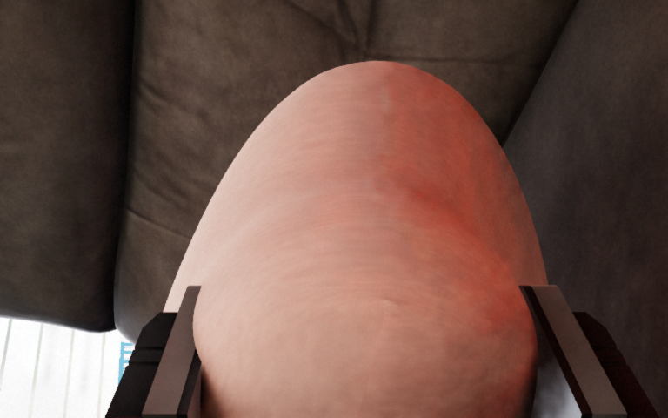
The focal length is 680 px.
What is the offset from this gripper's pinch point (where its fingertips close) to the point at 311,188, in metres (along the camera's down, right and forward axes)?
(-0.029, -0.012, 0.018)

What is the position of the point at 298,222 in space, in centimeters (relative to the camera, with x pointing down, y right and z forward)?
(0.2, -0.6, 11.1)

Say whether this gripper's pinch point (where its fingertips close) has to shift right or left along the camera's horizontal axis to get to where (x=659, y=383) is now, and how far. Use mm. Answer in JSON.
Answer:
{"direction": "right", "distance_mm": 150}

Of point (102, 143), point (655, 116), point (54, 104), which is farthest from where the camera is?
point (102, 143)

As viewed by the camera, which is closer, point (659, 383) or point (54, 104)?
point (659, 383)

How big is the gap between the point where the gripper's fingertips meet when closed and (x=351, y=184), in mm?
30

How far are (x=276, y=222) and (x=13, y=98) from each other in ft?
1.745

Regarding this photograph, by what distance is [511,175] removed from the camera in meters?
0.258

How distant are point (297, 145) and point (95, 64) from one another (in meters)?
0.430

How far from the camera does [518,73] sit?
495mm

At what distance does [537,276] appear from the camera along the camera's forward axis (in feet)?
0.739

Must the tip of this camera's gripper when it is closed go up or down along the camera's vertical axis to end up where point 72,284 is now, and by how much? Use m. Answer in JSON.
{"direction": "down", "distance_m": 0.059}

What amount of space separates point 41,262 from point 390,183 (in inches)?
25.71

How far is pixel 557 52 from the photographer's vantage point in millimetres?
475

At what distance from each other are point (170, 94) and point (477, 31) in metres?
0.262

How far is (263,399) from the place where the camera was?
98 mm

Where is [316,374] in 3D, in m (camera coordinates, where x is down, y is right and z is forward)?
(0.023, -0.002, 0.095)

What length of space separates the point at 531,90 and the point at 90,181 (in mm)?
411

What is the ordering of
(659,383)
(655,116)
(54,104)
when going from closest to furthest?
(659,383)
(655,116)
(54,104)

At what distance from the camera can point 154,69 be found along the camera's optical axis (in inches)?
22.58

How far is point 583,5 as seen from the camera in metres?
0.453

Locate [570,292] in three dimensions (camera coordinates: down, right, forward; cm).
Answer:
(4.9, 14.0, 40.4)

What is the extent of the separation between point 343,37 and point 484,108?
12.0 cm

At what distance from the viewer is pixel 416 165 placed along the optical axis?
0.589ft

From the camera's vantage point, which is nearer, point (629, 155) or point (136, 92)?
point (629, 155)

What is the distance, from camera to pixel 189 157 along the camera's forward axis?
0.609m

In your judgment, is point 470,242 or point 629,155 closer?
point 470,242
